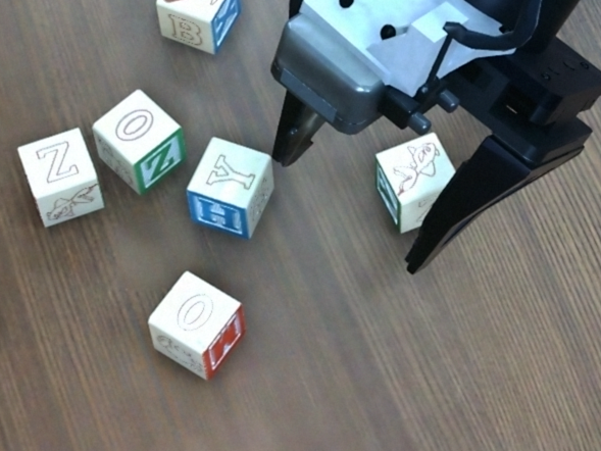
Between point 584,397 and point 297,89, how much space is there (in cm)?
25.0

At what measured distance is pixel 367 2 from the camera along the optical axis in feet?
2.17

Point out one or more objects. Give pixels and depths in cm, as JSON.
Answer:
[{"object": "white cube", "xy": [204, 342], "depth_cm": 82.5}]

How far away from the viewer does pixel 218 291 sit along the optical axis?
2.748 feet

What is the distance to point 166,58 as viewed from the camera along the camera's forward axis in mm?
935

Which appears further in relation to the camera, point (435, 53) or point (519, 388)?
point (519, 388)

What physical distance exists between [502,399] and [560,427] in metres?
0.03

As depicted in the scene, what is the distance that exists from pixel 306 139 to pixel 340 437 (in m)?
0.14

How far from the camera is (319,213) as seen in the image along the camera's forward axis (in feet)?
2.92

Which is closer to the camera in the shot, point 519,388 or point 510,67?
point 510,67

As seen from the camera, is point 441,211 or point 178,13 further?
point 178,13

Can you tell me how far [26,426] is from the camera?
84.3cm

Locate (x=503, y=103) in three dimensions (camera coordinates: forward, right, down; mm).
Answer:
(703, 75, -45)

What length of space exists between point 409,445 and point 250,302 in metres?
0.10

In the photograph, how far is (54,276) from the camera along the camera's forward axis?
2.883ft

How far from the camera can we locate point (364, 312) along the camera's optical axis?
86.3 cm

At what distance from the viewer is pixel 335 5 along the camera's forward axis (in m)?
0.66

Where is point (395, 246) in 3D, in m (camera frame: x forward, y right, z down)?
(0.879, 0.044, 0.010)
